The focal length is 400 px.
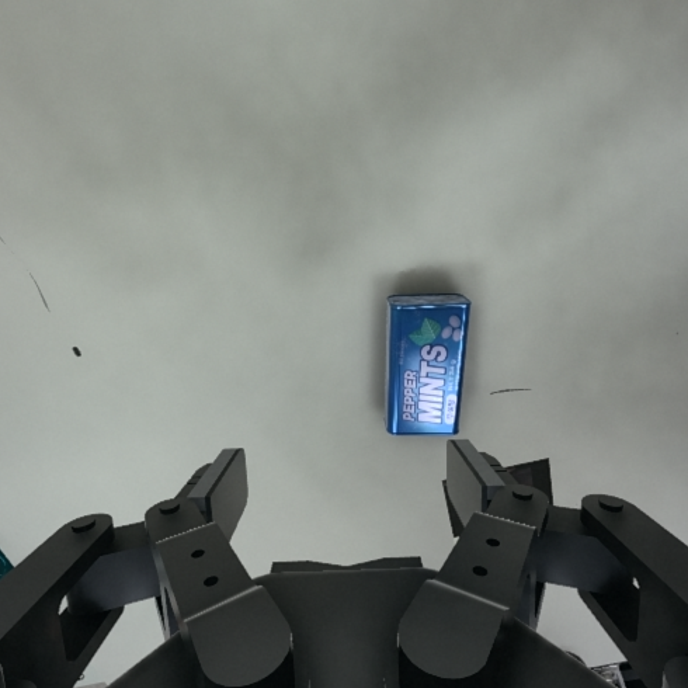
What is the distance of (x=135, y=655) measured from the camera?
32.6cm

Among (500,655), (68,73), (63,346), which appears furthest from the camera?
(63,346)

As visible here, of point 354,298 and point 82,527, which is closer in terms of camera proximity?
point 82,527

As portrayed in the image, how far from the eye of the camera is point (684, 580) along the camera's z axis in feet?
0.24

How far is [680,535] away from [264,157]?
0.37 m

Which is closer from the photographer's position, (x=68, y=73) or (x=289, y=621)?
(x=289, y=621)

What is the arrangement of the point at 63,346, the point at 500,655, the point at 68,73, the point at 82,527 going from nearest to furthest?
the point at 500,655
the point at 82,527
the point at 68,73
the point at 63,346

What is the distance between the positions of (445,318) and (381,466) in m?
0.11

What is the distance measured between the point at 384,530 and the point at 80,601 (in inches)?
8.72

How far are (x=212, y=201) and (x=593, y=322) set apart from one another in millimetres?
219

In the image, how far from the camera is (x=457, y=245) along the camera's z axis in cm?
21.5

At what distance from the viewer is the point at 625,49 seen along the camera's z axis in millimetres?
186

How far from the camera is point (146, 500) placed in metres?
0.27

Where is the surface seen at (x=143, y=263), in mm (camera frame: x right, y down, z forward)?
(-107, -43, 217)

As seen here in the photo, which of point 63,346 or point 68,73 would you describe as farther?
point 63,346

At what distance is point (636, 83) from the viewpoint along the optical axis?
19.0 centimetres

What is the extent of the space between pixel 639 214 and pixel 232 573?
0.25 metres

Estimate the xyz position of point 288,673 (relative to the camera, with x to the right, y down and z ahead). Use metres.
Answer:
(-0.007, 0.043, 0.053)

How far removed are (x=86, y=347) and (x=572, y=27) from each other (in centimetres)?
29.4

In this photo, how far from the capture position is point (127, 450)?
0.26 m

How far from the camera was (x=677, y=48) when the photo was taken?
7.32 inches

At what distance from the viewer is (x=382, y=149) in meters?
0.20

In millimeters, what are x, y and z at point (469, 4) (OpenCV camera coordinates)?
(55, -149, 179)
